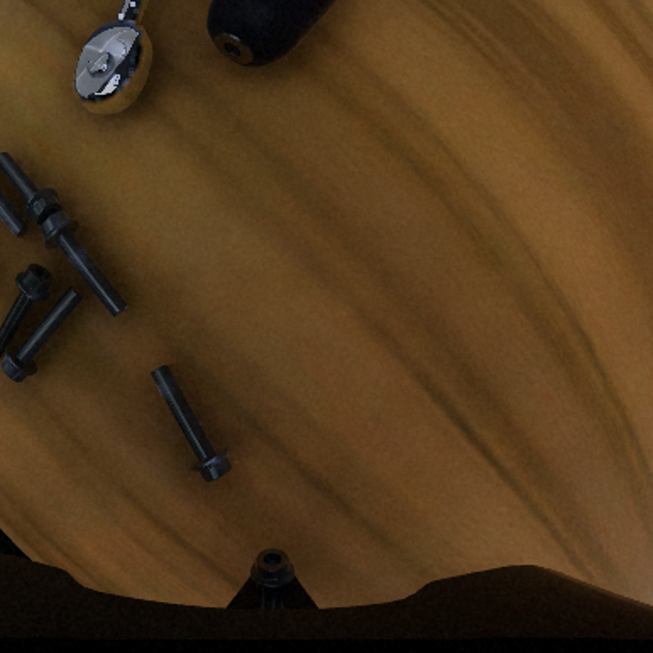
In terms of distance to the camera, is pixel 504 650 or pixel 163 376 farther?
pixel 163 376

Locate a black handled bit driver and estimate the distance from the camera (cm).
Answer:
(261, 19), 8.1 cm

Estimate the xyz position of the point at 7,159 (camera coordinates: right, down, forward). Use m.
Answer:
(-0.104, -0.055, 0.092)

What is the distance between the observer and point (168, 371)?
10.7 centimetres

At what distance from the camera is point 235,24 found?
8.1 cm

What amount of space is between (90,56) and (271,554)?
0.158 metres

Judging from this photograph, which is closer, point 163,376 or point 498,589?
point 498,589

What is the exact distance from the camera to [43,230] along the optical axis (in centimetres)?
9.2

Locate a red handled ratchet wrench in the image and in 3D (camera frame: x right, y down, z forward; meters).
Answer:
(98, 80), at (-0.063, -0.071, 0.084)

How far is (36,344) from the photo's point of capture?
9.7 cm

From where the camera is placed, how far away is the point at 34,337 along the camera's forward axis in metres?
0.097

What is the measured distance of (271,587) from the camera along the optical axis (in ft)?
0.309

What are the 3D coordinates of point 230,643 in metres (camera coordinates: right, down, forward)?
(-0.004, 0.016, 0.015)

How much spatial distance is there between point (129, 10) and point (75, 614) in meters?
0.142

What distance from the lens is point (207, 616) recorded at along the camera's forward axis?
0.046ft

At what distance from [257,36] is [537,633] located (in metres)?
0.118

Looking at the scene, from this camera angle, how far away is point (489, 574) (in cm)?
1.8
